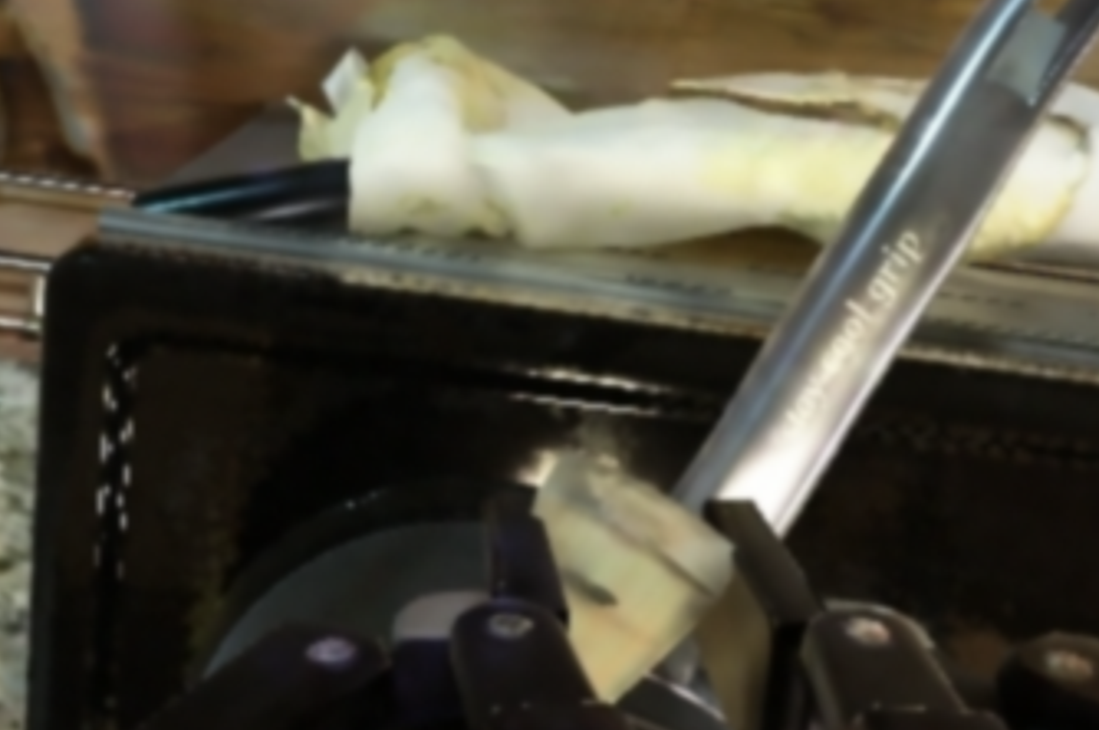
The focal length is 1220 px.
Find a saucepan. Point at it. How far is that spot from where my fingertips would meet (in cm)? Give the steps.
Where the fingertips would meet: pixel (612, 564), depth ≈ 17.2 cm
Saucepan: pixel (771, 412), depth ≈ 26.8 cm
Forward = object depth - fingertip depth = 26.8 - 17.2 = 9.6 cm
Right of the fingertips ≈ 4.8 cm
Down from the fingertips ≈ -2.4 cm
Total distance = √(forward² + right² + down²) = √(9.6² + 4.8² + (-2.4)²) = 11.0 cm
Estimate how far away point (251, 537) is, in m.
0.393
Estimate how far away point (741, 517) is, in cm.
16.1
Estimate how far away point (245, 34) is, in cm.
119.5
